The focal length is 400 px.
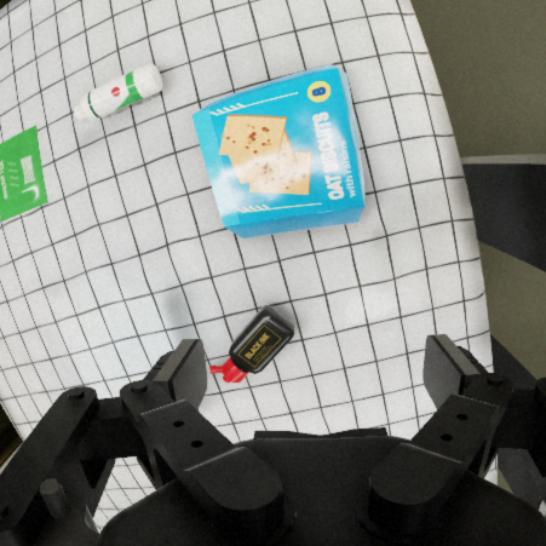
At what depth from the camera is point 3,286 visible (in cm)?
46.2

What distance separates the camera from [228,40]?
36.8 cm

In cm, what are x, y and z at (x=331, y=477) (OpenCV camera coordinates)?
(1.1, 4.0, 6.9)

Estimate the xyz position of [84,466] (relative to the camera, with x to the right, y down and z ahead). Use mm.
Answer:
(-56, 55, 97)

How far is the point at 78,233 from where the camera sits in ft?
1.424

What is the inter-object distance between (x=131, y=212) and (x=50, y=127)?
0.505ft

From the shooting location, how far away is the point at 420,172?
387mm

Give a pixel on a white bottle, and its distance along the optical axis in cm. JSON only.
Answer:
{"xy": [109, 93], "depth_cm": 35.9}

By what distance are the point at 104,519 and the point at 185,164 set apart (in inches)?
23.71

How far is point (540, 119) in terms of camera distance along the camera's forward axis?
3.180ft

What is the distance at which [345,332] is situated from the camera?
1.435ft

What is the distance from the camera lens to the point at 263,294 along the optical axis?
0.434 m

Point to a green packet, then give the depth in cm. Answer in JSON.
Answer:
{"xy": [9, 160], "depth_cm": 41.5}

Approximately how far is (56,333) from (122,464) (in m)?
0.218

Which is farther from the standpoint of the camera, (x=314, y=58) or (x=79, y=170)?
(x=79, y=170)

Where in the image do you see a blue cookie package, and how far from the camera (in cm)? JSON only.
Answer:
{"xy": [311, 150], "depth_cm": 34.7}

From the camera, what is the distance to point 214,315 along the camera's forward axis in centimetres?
44.5

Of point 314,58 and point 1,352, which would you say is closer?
point 314,58

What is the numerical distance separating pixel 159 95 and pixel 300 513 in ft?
1.386

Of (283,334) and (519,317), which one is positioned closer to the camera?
(283,334)

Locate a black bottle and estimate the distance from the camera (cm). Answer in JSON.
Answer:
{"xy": [245, 355], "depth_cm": 42.0}
